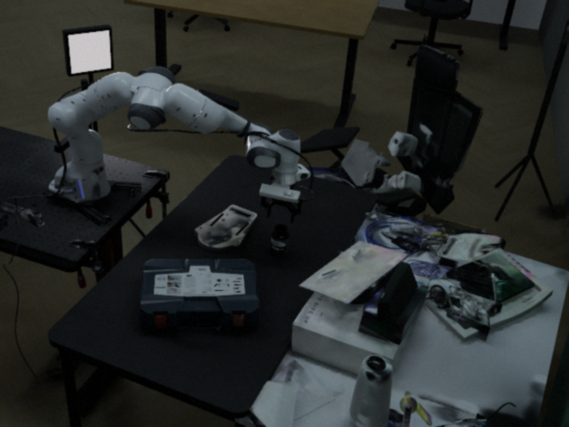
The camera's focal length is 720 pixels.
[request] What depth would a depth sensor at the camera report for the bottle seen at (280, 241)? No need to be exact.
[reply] ~2.6 m
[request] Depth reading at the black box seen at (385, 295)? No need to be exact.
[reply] ~2.1 m
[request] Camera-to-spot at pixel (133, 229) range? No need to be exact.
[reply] ~3.9 m
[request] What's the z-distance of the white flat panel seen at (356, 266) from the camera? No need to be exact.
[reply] ~2.3 m
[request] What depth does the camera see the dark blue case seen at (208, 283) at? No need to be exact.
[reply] ~2.3 m
